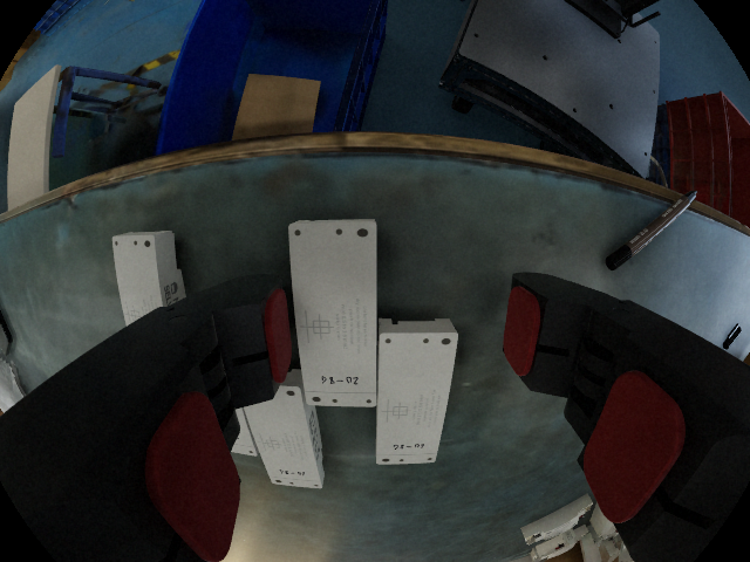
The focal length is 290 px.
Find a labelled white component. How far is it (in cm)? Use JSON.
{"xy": [332, 357], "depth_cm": 13.2}
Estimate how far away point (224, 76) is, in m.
0.611
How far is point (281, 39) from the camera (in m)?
0.697
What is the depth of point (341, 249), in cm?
11.9
